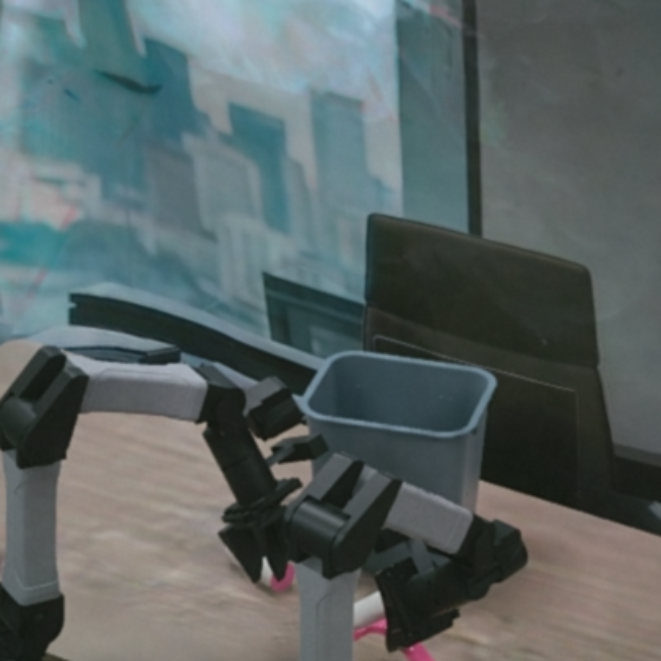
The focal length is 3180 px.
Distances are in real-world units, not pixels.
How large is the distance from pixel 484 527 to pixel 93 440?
0.960 m

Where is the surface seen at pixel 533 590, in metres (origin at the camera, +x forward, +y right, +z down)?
(4.264, 0.273, 0.349)

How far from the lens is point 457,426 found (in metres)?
4.345

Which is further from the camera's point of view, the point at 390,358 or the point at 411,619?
the point at 390,358

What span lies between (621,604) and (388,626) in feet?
1.304

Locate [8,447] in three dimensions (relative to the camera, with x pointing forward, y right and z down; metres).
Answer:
(3.880, -0.392, 0.143)

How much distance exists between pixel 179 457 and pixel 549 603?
2.099 ft

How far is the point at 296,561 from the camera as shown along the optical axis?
3.653 m

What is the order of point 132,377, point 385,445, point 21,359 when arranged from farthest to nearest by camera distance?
point 21,359, point 385,445, point 132,377

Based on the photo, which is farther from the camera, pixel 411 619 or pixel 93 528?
pixel 93 528

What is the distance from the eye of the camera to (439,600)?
12.723 feet

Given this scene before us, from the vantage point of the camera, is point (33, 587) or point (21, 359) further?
point (21, 359)

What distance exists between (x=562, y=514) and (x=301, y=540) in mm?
884

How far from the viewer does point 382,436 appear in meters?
4.180

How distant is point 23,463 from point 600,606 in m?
0.853

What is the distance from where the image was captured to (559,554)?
14.257ft

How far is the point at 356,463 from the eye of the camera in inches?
144.46

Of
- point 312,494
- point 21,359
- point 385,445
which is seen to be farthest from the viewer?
point 21,359

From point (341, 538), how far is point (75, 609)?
0.723 metres

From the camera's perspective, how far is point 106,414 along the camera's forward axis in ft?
15.372

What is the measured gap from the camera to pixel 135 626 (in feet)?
13.712

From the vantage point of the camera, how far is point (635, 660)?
4.115 meters

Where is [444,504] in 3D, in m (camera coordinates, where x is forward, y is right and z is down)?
(3.759, 0.135, 0.206)
